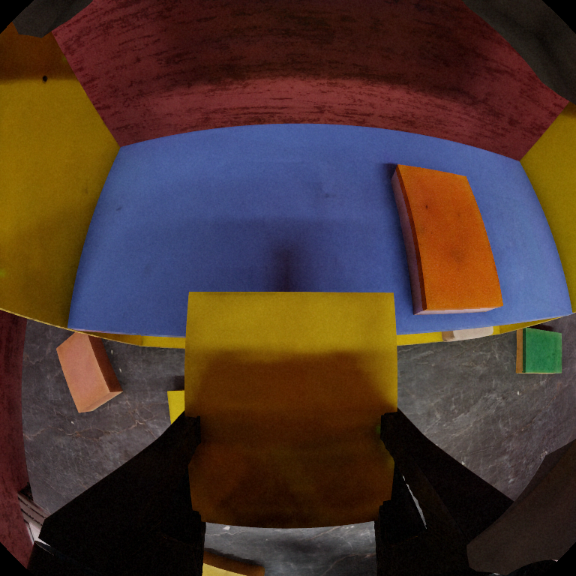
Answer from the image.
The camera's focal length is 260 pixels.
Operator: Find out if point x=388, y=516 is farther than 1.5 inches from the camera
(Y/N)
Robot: Y
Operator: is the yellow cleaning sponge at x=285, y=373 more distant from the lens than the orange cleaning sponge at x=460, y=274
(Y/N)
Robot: N
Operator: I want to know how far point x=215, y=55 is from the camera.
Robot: 264 millimeters
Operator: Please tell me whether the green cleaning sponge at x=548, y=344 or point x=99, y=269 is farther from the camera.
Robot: The green cleaning sponge at x=548, y=344
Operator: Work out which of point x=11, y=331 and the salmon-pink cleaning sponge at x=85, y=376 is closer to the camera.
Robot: The salmon-pink cleaning sponge at x=85, y=376
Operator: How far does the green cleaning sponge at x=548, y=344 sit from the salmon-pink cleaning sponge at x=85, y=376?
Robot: 682 millimeters
